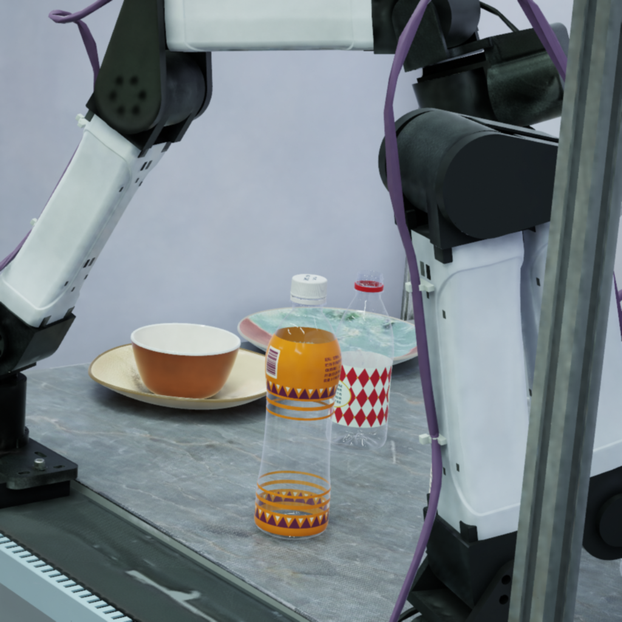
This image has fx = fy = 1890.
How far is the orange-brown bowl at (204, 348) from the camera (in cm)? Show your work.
Physical size ≈ 10.1 cm
Opposite edges: (134, 356), (233, 364)
Size in the image = √((233 - 134)² + (364 - 356)²) = 99 px
Distance = focal length × physical size / size in the image = 1890 × 10.1 / 99 = 192.8 cm
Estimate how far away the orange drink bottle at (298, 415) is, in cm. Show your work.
Physical size ≈ 20.4 cm
Opposite edges: (290, 539), (307, 298)
Size in the image = √((307 - 290)² + (539 - 298)²) = 242 px
Distance = focal length × physical size / size in the image = 1890 × 20.4 / 242 = 159.3 cm
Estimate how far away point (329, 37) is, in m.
1.454
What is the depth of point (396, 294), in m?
2.401
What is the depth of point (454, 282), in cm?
112.5
